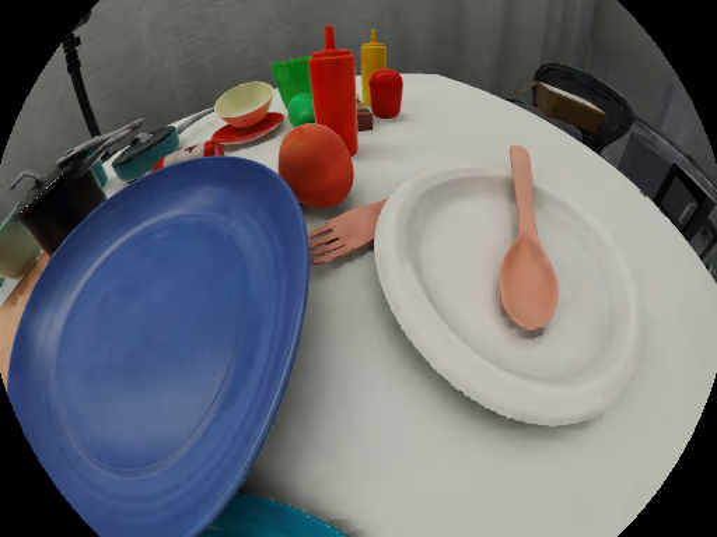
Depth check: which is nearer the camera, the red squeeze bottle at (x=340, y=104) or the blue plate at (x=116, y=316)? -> blue plate
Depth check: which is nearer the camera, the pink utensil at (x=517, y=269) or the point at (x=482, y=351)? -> point at (x=482, y=351)
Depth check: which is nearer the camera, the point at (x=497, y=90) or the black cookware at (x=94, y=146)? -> black cookware at (x=94, y=146)
